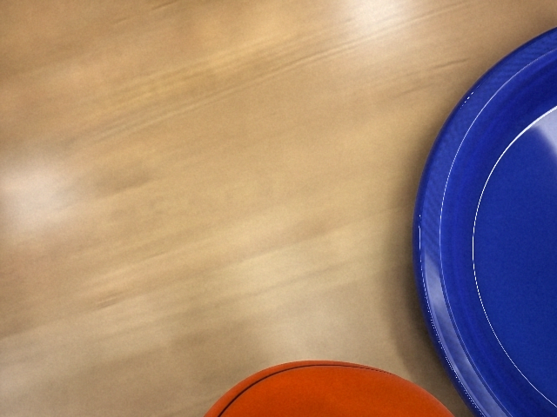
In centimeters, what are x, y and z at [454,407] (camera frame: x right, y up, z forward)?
(7.7, -8.7, 25.1)

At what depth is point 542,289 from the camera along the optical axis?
25.6 centimetres

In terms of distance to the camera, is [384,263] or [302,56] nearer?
[384,263]

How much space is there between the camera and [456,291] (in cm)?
23.8

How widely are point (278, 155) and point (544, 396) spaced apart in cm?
16.1

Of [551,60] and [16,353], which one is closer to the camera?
[551,60]

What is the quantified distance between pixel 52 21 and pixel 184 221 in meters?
0.136

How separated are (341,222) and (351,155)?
34 mm

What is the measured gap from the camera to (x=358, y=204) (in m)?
0.274

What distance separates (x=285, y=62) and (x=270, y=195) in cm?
6.9

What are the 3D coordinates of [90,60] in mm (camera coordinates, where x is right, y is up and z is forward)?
(-99, 78, 304)

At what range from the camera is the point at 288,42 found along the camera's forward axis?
295 millimetres

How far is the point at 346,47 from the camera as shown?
29.2 centimetres

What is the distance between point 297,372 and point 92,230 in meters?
0.169

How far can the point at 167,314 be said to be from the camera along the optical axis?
27.2cm

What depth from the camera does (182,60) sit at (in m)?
0.299

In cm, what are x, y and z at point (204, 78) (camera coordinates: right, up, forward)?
(-3.8, 6.7, 29.6)

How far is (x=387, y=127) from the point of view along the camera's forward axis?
28.1 cm

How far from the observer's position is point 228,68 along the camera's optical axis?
0.296 meters

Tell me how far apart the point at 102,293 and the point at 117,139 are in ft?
0.255

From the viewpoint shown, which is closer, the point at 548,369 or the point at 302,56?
the point at 548,369
